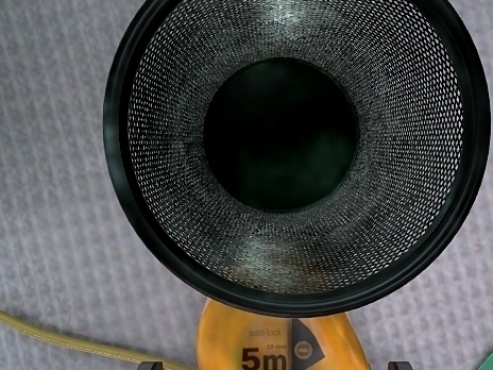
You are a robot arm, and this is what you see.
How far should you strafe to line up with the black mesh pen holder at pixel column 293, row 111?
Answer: I'd say 0.008 m to the right.
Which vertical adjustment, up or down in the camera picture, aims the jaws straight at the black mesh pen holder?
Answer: Go up.
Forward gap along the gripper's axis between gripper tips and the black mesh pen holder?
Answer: I'd say 0.051 m.
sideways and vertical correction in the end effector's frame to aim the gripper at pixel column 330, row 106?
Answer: The in-plane displacement from the gripper axis to pixel column 330, row 106 amounts to 0.027 m to the right and 0.103 m up.
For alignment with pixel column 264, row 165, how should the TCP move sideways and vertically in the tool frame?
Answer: Just 0.007 m to the left and 0.073 m up.
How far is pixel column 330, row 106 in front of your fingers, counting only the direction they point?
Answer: Roughly 0.052 m.
